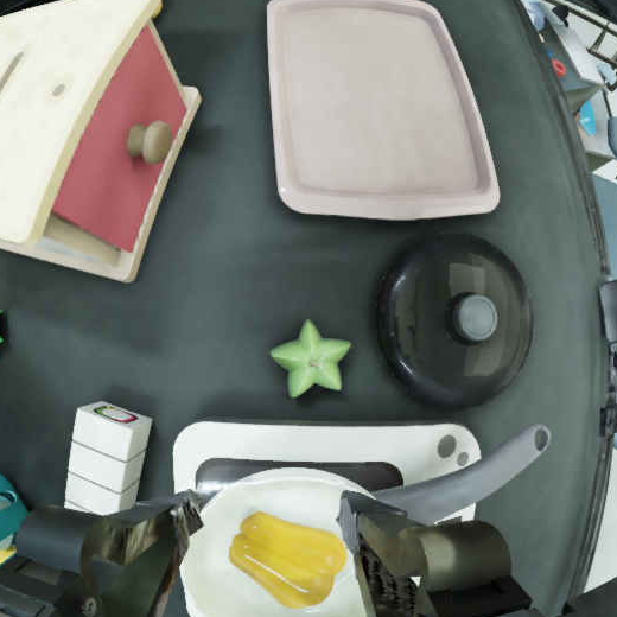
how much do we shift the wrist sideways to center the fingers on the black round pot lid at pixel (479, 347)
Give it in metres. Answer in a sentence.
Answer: To line the gripper up with the black round pot lid at pixel (479, 347), it needs to move 0.124 metres to the right.
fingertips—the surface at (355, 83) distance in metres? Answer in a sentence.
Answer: From the fingertips, the distance to the surface at (355, 83) comes to 0.273 metres.
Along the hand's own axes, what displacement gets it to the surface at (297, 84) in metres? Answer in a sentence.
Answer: The TCP reaches the surface at (297, 84) after a tool-frame translation of 0.012 metres to the right, 0.253 metres up and 0.080 metres forward.
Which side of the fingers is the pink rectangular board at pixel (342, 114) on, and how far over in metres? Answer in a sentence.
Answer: The left/right displacement of the pink rectangular board at pixel (342, 114) relative to the tool tip is 0.044 metres to the right.
